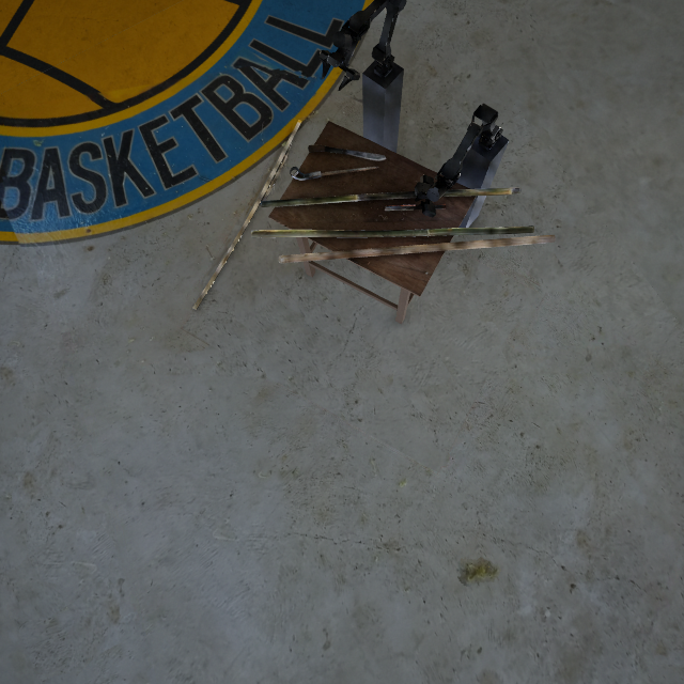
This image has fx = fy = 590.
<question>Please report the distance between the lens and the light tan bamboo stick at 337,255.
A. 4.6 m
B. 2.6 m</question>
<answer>B</answer>
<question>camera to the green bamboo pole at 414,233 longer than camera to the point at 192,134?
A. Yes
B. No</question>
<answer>B</answer>
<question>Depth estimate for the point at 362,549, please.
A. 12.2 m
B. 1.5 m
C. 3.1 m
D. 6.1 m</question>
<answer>C</answer>
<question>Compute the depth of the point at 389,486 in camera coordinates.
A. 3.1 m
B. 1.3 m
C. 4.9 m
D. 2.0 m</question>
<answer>A</answer>
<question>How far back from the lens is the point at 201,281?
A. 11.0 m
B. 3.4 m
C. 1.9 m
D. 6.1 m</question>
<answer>B</answer>
